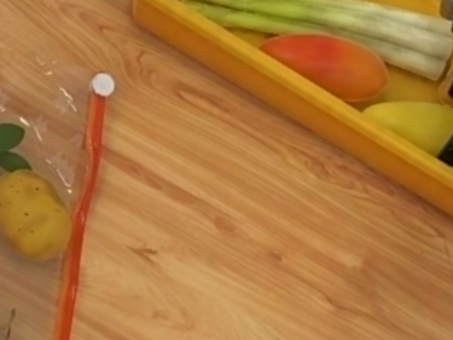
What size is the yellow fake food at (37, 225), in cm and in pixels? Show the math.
Real size ≈ 6.9 cm
Opposite edges: (11, 173), (53, 256)
Size in pixels = √((53 − 11)² + (256 − 173)²) = 93 px
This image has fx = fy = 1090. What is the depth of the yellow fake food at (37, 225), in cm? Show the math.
Depth = focal length × real size / size in pixels = 1090 × 6.9 / 93 = 80.9 cm
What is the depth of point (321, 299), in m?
0.881
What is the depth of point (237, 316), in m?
0.853
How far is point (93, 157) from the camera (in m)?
0.837
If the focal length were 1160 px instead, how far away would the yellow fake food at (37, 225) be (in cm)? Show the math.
Depth = focal length × real size / size in pixels = 1160 × 6.9 / 93 = 86.1 cm
